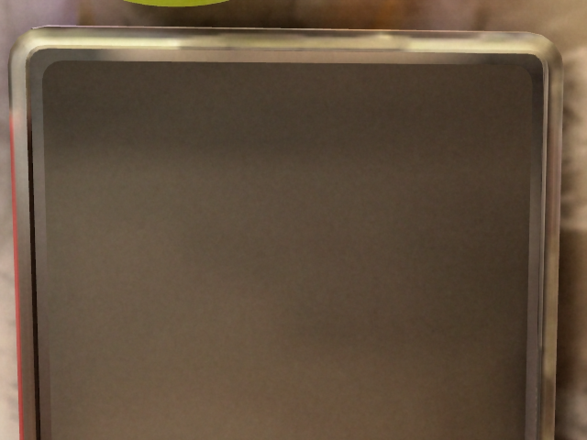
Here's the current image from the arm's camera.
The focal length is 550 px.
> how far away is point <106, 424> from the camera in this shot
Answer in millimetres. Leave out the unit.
85
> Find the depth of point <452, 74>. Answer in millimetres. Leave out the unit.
84
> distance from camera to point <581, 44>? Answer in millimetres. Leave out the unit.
95
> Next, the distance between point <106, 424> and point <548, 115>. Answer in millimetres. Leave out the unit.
84
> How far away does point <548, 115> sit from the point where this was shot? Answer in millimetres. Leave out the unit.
85
